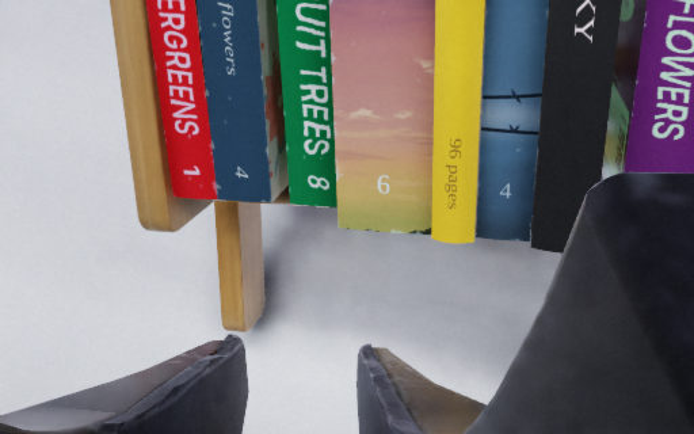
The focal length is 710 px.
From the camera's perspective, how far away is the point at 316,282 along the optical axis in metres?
0.34

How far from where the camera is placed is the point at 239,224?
0.30 m

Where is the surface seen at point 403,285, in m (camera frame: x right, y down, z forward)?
(0.026, 0.032, 0.333)

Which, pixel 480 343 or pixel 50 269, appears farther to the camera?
pixel 50 269

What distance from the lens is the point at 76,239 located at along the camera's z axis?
37.5 centimetres

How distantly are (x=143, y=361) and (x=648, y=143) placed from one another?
249 mm

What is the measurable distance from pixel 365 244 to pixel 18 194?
0.655 ft

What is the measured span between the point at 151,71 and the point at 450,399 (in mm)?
169

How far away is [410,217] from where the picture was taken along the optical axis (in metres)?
0.20

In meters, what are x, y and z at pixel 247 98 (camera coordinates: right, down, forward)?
(-0.031, -0.036, 0.217)

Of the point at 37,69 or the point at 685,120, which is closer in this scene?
the point at 685,120

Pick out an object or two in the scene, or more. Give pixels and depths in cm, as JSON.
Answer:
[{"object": "yellow book", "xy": [456, 187], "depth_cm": 19.2}, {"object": "wooden shelf", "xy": [159, 204], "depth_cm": 23.5}]

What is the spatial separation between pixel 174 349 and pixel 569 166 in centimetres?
22.6

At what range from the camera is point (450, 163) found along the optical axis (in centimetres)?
19.0

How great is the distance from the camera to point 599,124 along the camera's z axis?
175 millimetres

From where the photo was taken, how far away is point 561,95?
174 mm

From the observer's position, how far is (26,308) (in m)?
0.36

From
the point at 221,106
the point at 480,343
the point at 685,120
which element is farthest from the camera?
the point at 480,343
